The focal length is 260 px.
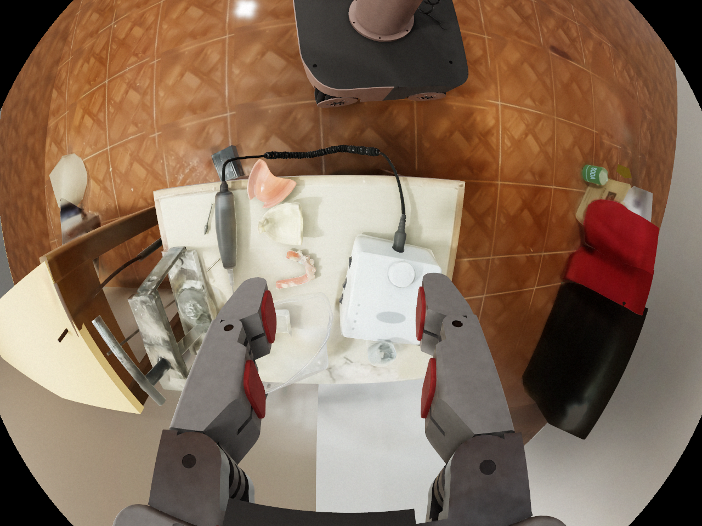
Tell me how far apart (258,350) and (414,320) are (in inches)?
8.95

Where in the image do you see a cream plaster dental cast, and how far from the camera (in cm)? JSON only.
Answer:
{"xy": [284, 230], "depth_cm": 33.7}

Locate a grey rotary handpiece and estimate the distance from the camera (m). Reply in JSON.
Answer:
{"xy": [224, 227], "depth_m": 0.320}

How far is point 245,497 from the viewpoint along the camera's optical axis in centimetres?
7.1

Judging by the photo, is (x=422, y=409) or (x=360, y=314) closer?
(x=422, y=409)

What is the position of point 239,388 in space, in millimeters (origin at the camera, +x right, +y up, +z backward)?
(-47, -53, -96)

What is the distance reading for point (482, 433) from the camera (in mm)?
71

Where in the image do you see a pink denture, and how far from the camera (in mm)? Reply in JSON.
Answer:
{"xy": [297, 282], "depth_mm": 376}

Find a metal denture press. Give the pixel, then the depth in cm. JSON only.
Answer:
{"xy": [170, 351], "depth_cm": 27.6}

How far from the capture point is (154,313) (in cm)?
25.9

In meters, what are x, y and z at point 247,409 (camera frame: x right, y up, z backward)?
(-0.046, -0.064, -0.097)

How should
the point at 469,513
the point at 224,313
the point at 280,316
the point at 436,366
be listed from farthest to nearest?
the point at 280,316 > the point at 224,313 > the point at 436,366 > the point at 469,513

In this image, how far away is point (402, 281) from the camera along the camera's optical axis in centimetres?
31.1

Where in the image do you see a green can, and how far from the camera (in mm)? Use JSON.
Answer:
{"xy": [590, 174], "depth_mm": 907}

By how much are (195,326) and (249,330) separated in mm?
299

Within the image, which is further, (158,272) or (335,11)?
(335,11)

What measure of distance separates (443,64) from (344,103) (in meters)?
0.362

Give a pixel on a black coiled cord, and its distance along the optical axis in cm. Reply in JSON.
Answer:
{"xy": [341, 148], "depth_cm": 41.4}

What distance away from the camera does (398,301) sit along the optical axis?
1.055 feet

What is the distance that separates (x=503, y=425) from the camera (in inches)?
2.84

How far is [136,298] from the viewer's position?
9.78 inches

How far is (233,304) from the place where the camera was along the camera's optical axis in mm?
152

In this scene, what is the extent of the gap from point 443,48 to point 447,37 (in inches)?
1.90
